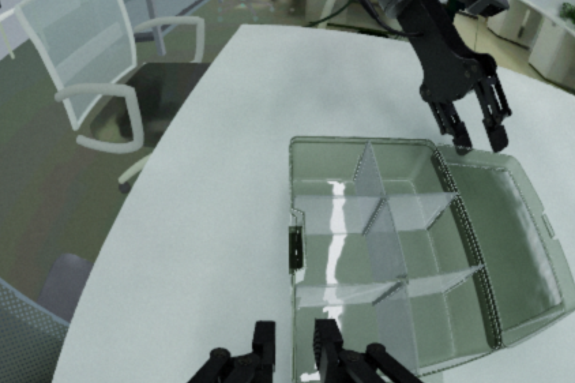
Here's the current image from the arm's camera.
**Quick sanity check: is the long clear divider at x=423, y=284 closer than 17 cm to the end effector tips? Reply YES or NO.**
YES.

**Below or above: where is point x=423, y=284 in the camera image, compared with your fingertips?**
Above.

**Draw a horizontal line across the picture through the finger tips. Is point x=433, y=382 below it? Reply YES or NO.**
YES.

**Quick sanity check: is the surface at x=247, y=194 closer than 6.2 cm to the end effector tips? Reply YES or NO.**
NO.

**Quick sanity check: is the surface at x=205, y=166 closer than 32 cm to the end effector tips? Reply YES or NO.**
YES.

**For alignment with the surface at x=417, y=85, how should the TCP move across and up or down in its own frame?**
Right 18.4 cm; up 16.9 cm.

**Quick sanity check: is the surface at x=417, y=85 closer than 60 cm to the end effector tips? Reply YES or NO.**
YES.

